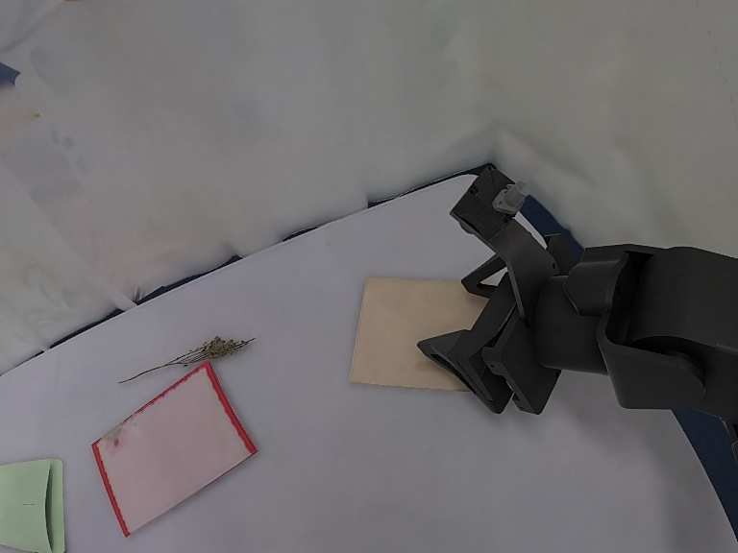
Along the camera's viewing axis, the point at [287, 253] is 384 millimeters out.
The image puts the point at [519, 270] at a depth of 176 millimeters.
The distance between the lens and the pink red-bordered letter paper seen at [185, 462] is 256 millimeters.
From the pink red-bordered letter paper seen at [185, 462] to the dried flower sprig seen at [224, 347] it is 115 millimeters.
Between the point at [314, 519] and the point at [519, 270], the distance is 228 millimeters.
Along the camera's viewing axis, the dried flower sprig seen at [224, 347] is 317 millimeters out.
